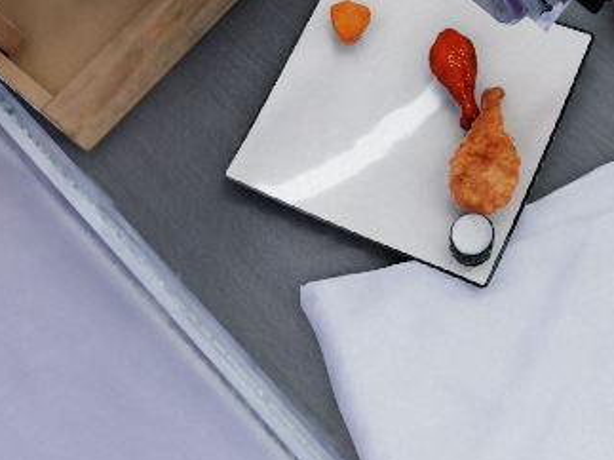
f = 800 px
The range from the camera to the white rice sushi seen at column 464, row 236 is 0.561 meters.
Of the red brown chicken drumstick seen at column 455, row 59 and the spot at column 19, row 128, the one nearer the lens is the red brown chicken drumstick seen at column 455, row 59.
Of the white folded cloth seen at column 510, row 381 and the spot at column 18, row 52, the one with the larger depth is the spot at column 18, row 52.
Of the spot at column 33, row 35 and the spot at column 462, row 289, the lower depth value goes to the spot at column 462, row 289.
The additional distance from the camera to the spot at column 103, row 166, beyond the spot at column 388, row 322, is 0.088 meters.
